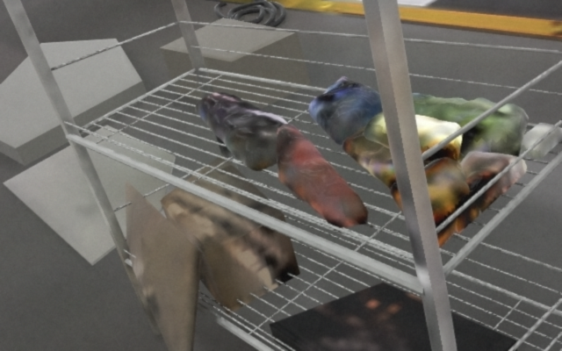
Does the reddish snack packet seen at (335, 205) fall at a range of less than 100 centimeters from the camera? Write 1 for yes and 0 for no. 1
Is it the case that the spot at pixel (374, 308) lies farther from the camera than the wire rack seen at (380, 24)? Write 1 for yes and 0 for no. 1
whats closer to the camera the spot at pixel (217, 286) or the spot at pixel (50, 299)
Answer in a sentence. It looks like the spot at pixel (217, 286) is nearer.
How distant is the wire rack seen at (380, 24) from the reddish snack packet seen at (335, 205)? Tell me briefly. About 21.7 centimeters apart.
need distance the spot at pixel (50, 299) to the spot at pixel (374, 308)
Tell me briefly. Approximately 80.4 centimeters.
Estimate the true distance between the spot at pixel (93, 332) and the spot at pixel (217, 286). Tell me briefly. Approximately 43.6 centimeters.
